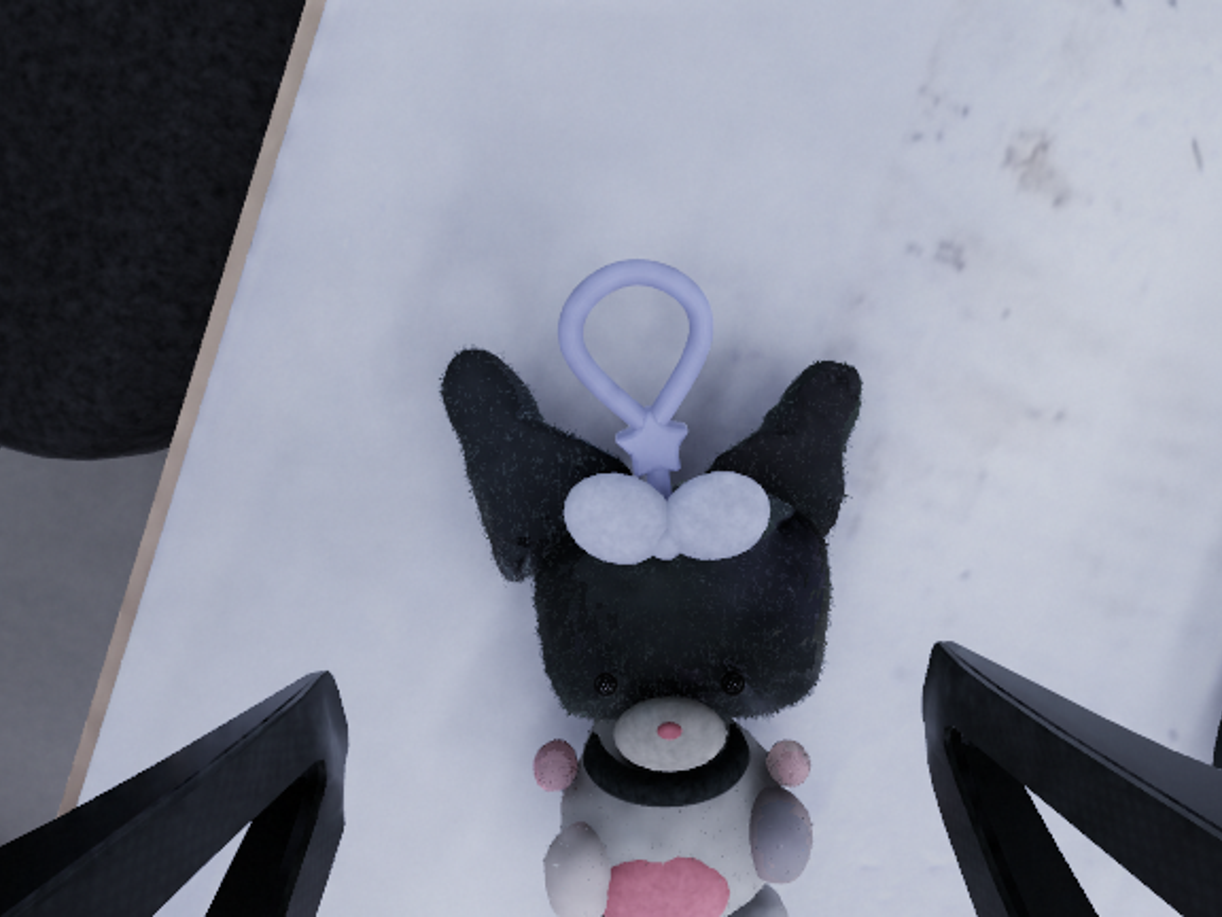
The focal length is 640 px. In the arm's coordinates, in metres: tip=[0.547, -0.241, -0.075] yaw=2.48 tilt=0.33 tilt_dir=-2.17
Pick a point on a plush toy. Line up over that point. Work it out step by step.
Plush toy: pixel (652, 831)
Spot straight below the gripper: (637, 635)
Offset right in the image ≈ 0.002 m
Offset up in the image ≈ -0.042 m
Image right, in the arm's axes = (cos(yaw), sin(yaw)) = (cos(2.48), sin(2.48)) = (-0.789, 0.614)
Image up, in the arm's axes = (-sin(yaw), cos(yaw)) = (-0.614, -0.789)
Move = offset right * image right + offset up * image up = 0.002 * (-0.789, 0.614) + (-0.042) * (-0.614, -0.789) = (0.024, 0.034) m
New position = tip + move = (0.547, -0.241) + (0.024, 0.034) = (0.571, -0.207) m
Length of the move = sqrt(0.024^2 + 0.034^2) = 0.042 m
Lined up before the move (within 0.02 m)? 0.042 >= 0.02, so no
